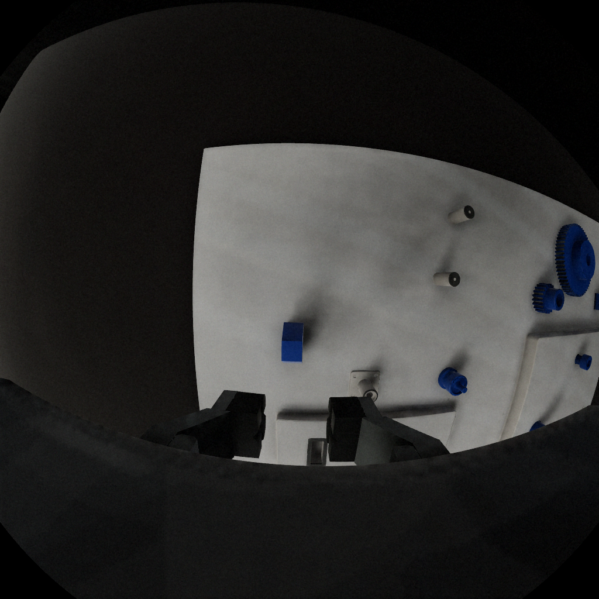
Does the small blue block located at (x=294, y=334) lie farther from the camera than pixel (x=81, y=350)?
nope

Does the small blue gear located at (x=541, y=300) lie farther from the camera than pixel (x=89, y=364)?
nope

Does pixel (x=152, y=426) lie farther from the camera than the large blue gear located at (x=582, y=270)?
nope

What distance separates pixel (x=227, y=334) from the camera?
14.1 centimeters

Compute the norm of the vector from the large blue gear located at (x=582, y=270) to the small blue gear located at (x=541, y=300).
5.8 centimeters

